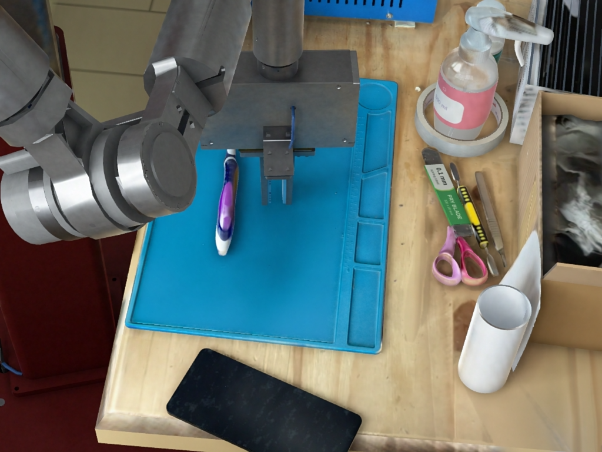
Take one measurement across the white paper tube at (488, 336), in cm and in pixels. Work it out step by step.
Real span ≈ 4.6 cm
Edge pixels: (468, 330), (519, 347)
Span in the image = √((519 − 468)² + (347 − 330)²) = 54 px
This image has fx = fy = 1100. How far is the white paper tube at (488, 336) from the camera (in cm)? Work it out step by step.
Distance from the camera = focal length × real span ÷ span in the image = 1100 × 4.6 ÷ 54 = 93.7 cm
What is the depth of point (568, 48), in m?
1.176
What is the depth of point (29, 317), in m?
1.427
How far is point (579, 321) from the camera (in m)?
1.000
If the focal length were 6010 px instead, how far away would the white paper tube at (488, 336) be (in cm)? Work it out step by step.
Distance from the camera = focal length × real span ÷ span in the image = 6010 × 4.6 ÷ 54 = 512.0 cm
